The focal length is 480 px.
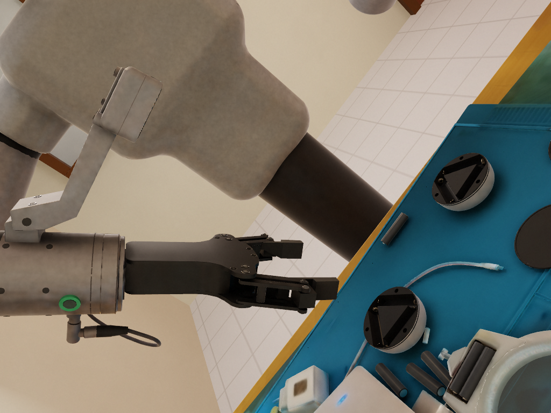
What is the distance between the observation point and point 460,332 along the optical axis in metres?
0.43

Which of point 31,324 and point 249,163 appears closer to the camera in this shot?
point 249,163

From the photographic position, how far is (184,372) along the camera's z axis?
7.203ft

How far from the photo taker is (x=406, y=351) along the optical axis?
465 mm

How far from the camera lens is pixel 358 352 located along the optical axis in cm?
50.7

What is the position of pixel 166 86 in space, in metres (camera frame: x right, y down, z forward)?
(-0.137, -0.151, 0.607)

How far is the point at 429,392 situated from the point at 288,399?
16.1cm

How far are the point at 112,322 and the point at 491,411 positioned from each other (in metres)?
2.05

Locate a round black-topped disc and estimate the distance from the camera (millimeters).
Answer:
(452, 179), 515 millimeters

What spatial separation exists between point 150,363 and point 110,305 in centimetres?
188.9

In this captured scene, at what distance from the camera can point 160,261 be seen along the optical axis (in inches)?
13.21

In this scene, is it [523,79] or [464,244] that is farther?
[523,79]

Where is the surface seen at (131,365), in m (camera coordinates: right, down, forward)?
(-0.577, 0.640, 1.944)

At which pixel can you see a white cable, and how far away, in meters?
[482, 264], 0.447 meters

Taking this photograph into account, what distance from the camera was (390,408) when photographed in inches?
16.31

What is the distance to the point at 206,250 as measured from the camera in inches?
14.43

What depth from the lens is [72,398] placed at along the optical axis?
1.53 m

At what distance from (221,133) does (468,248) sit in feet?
1.16

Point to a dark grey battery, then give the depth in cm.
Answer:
(387, 376), 45.0 cm

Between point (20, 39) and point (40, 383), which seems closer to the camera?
point (20, 39)
